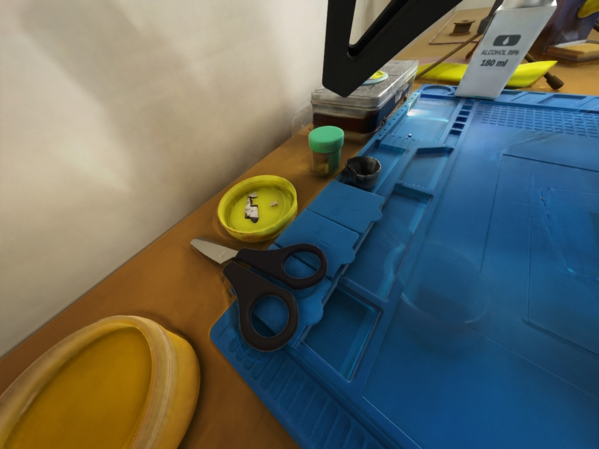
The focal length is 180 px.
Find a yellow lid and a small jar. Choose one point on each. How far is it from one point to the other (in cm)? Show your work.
Yellow lid: at (269, 229), depth ≈ 14.2 cm
Small jar: at (325, 164), depth ≈ 18.4 cm
Gap across the image ≈ 8.3 cm
Depth gap = 18.4 - 14.2 = 4.2 cm
Straight-line distance = sqrt(gap across the image^2 + depth gap^2) = sqrt(8.3^2 + 4.2^2) = 9.3 cm
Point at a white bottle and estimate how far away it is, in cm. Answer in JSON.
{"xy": [488, 77], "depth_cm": 23.1}
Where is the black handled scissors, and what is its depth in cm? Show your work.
Position in the image: (249, 294)
Opposite edges: (253, 347), (259, 249)
Size in the image = sqrt((259 - 253)^2 + (347 - 249)^2) = 98 px
Actual size ≈ 5.5 cm
Distance = focal length * actual size / size in the image = 180 * 5.5 / 98 = 10.1 cm
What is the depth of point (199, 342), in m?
0.111
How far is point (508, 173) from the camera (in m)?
0.164
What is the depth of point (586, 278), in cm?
10.5
